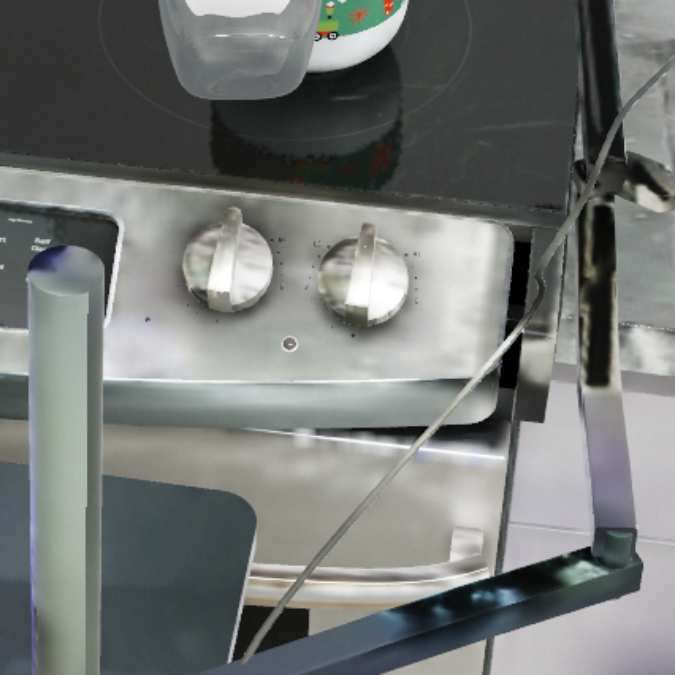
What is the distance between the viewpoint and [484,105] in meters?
1.741

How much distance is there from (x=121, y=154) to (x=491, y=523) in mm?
309

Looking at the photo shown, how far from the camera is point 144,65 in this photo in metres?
1.754

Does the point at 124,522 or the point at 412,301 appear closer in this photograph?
the point at 124,522

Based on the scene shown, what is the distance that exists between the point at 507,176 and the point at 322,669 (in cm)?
46.6

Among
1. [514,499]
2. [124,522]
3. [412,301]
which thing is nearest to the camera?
[124,522]

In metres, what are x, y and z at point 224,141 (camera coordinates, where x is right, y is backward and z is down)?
(-0.067, -1.706, -0.116)

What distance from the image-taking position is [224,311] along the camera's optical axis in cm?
164.2

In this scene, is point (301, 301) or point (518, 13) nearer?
point (301, 301)

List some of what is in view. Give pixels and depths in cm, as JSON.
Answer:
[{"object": "clear plastic bottle", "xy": [227, 35], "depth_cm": 148.2}, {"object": "stove knob", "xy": [230, 268], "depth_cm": 161.5}]

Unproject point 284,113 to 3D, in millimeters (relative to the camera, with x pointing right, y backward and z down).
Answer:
(-32, -1727, -134)

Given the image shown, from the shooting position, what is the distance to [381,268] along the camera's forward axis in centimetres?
163.2

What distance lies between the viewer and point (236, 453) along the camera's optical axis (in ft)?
5.590

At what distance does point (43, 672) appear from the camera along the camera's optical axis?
48.60 inches

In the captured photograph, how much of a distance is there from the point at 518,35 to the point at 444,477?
28.9 cm

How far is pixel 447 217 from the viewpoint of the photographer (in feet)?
5.449

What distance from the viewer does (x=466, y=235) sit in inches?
65.24

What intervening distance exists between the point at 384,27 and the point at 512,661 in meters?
0.424
